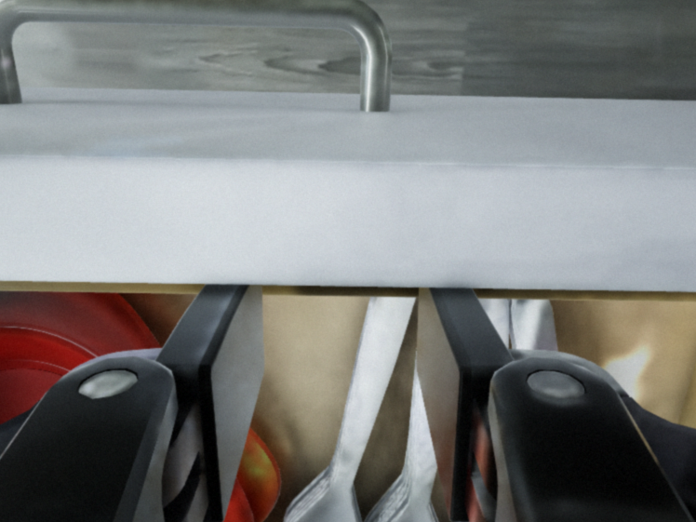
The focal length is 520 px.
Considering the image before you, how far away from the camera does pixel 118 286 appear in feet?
0.34

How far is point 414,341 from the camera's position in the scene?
19.5 cm

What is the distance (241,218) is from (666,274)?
63 mm

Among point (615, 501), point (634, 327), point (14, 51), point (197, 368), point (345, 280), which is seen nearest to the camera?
point (615, 501)

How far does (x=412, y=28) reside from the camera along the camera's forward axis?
808mm

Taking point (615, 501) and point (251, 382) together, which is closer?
point (615, 501)

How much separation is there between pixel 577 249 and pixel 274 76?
82.4 centimetres

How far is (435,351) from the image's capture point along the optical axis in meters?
0.07

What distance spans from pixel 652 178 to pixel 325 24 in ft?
0.31

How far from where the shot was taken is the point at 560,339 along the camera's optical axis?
195mm

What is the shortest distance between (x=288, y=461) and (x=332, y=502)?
2.5 centimetres

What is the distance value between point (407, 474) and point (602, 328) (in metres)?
0.09

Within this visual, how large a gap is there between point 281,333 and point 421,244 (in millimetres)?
126

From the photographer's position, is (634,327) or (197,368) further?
(634,327)

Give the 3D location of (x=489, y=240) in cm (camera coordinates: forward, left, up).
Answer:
(7.6, -2.1, 0.3)

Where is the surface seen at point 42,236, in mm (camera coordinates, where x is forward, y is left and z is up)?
(76, 44, 3)

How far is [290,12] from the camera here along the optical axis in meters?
0.13

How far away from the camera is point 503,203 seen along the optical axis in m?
0.07

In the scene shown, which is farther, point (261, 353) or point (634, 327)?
point (634, 327)

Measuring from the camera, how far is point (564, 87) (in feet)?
2.75

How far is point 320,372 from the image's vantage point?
0.20 meters

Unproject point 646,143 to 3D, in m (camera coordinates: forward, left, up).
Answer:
(0.094, -0.054, 0.021)

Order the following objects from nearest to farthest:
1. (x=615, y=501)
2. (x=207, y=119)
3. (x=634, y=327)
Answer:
(x=615, y=501) < (x=207, y=119) < (x=634, y=327)
